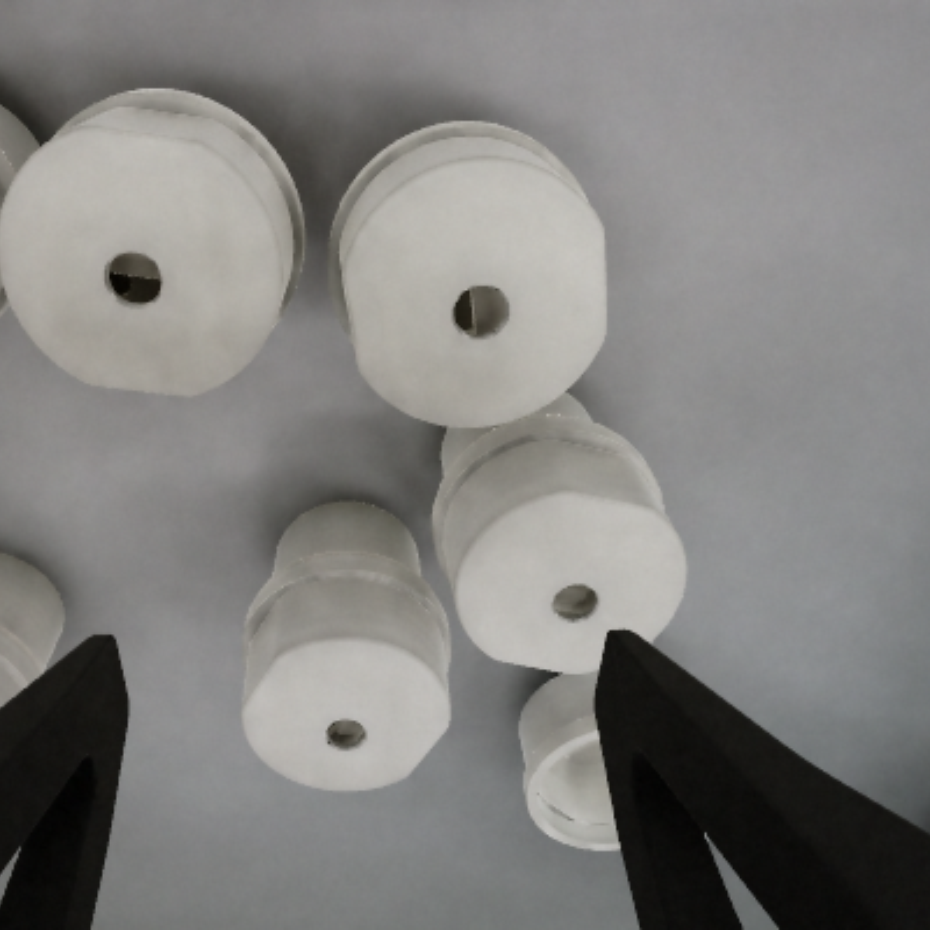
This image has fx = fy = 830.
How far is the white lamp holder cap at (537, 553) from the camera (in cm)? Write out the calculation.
Physical size ≈ 4.4 cm
Opposite edges: (451, 588), (662, 504)
Size in pixels = sqrt((662 - 451)^2 + (588 - 504)^2) = 227 px
Depth = focal length * physical size / size in pixels = 830 * 4.4 / 227 = 16.1 cm
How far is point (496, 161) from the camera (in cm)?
12.5
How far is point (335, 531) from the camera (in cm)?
21.0
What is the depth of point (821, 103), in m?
0.177
